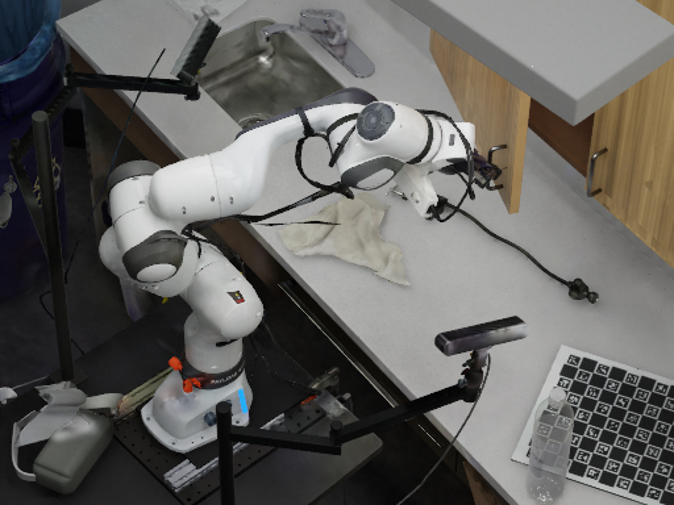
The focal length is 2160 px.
So how far away from us is the tap spout at pixel 283,28 in this picture? (in meters)
4.77 m

Estimate the true distance between the water bottle at pixel 544,479 and point 183,253. (in meters)
0.83 m

How far from the camera would you say point 528,404 is? (in meters)
4.23 m

Find the distance between the grey-green rounded case at pixel 66,470 and the camera. (in meters)
4.10 m

What's the straight distance from point 88,324 over to the cream cloth at pixel 354,230? (in meters)
1.23 m

